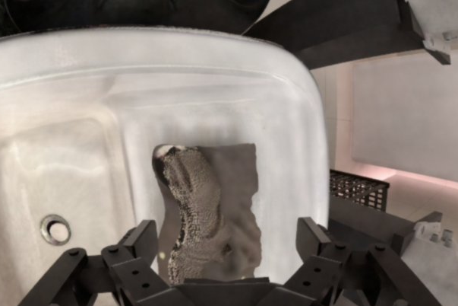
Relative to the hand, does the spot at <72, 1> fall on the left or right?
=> Left.
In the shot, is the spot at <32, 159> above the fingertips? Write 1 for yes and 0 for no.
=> 1.
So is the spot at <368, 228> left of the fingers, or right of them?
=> Right.
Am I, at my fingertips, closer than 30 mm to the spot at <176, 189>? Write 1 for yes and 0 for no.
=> 0
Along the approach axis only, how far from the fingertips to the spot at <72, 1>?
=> About 13.0 cm.
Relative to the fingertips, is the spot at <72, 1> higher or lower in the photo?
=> Higher.
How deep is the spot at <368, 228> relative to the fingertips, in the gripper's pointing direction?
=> About 21.6 cm.
